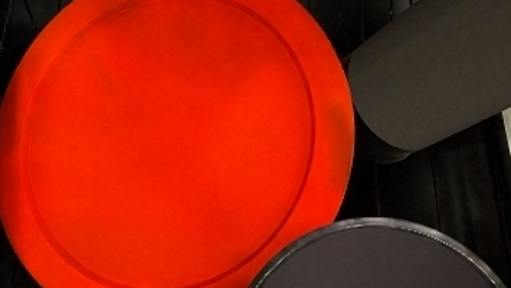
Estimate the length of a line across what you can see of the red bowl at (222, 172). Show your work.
Physical size ≈ 15.6 cm
Opposite edges: (30, 273), (307, 11)
Size in the image = √((307 - 30)² + (273 - 11)²) = 381 px
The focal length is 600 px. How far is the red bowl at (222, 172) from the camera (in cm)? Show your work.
Depth = focal length × physical size / size in the image = 600 × 15.6 / 381 = 24.6 cm
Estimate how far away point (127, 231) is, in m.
0.245
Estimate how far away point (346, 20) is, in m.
0.344
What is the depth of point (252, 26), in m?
0.251
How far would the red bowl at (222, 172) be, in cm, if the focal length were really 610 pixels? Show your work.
Depth = focal length × physical size / size in the image = 610 × 15.6 / 381 = 25.0 cm
